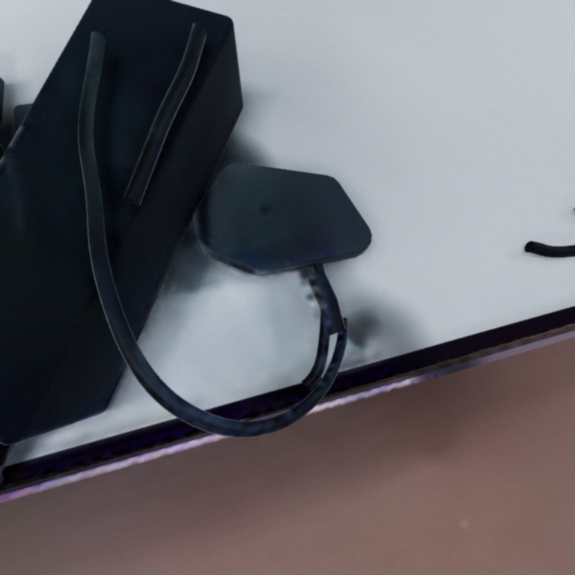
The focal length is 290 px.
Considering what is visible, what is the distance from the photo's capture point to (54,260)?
0.12 m

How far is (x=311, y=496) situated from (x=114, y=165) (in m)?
0.18

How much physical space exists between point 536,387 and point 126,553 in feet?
0.77

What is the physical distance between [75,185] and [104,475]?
0.14 m

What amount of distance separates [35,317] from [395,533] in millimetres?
193

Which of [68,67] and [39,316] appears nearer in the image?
[39,316]

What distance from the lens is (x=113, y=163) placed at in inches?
4.95

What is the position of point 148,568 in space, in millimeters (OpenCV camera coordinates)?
(-67, 136, 141)

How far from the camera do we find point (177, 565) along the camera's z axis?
14.2 centimetres

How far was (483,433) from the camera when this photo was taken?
0.16 m

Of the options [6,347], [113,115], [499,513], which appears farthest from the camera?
[499,513]

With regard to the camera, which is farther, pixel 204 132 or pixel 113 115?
pixel 204 132

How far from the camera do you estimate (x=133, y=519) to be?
0.14m

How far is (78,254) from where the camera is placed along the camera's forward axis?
116 mm

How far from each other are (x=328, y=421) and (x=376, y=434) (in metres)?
0.03

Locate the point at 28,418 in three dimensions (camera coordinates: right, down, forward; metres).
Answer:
(-0.092, 0.047, 0.103)

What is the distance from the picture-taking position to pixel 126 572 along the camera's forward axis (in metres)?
0.14

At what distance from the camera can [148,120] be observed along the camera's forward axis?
13.1 cm

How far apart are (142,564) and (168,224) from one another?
0.17m

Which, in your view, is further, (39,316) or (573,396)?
(573,396)

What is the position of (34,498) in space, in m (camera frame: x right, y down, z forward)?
(-0.126, 0.105, 0.146)

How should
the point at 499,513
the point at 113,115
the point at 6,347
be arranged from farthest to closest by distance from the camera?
the point at 499,513 → the point at 113,115 → the point at 6,347

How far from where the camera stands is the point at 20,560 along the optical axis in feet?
0.46
